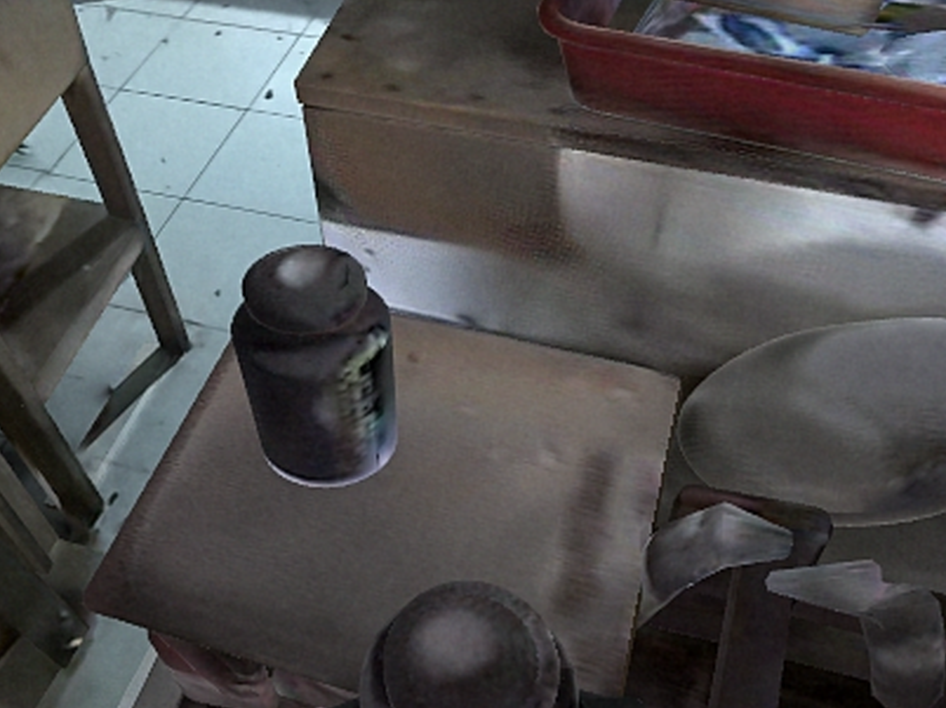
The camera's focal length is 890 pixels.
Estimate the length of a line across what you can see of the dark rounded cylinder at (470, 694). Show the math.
True size: about 4.8 cm
Endpoints: (360, 700), (578, 689)
Apparent size = sqrt((578 - 360)^2 + (700 - 689)^2) = 218 px
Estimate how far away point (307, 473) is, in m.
0.325
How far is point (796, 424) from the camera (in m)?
0.451
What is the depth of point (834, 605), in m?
0.293
